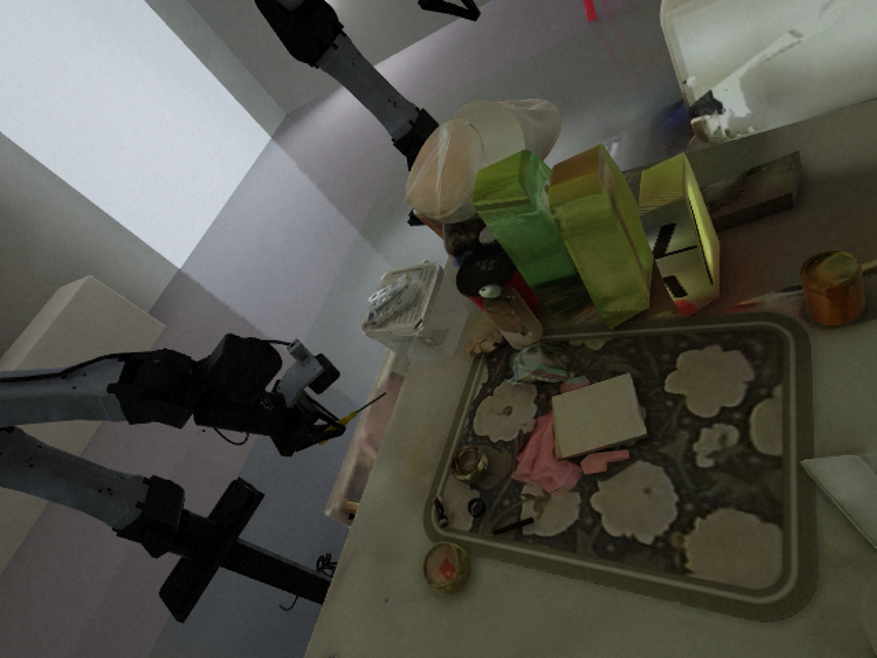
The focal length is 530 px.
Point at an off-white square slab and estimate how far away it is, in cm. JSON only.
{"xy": [595, 411], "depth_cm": 59.5}
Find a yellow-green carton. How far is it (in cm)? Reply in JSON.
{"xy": [581, 195], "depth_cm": 53.9}
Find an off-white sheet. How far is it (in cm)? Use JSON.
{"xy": [842, 477], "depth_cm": 44.2}
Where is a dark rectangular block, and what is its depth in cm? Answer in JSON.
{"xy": [736, 192], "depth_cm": 65.2}
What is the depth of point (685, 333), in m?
0.604
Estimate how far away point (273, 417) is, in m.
0.686
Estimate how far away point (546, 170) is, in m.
0.633
